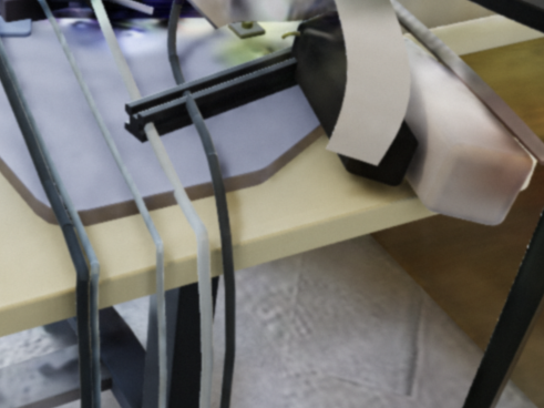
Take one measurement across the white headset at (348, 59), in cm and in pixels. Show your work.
Real size ≈ 9.2 cm
Endpoints: (306, 100), (405, 7)
Size in pixels = sqrt((405 - 306)^2 + (100 - 7)^2) = 136 px
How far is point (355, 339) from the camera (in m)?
1.553
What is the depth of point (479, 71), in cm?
222.0
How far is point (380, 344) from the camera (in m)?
1.549
